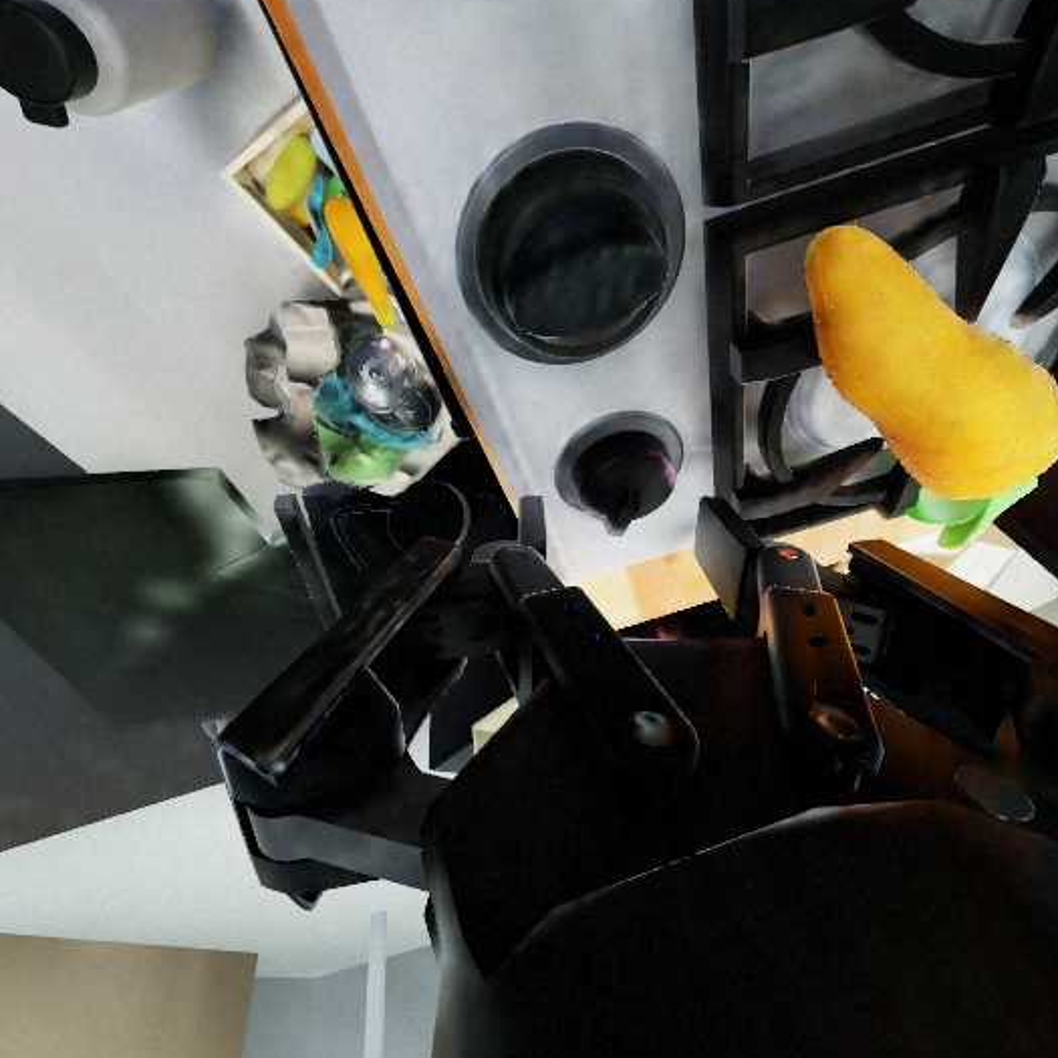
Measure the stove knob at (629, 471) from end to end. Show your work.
Real size ≈ 3.6 cm
Opposite edges: (582, 507), (665, 445)
Apparent size = √((665 - 582)² + (507 - 445)²) = 104 px
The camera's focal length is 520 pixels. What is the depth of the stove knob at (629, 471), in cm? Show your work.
Depth = focal length · real size / apparent size = 520 · 3.6 / 104 = 18.0 cm
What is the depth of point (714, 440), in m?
0.190
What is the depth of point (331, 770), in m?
0.069
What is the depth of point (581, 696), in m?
0.075
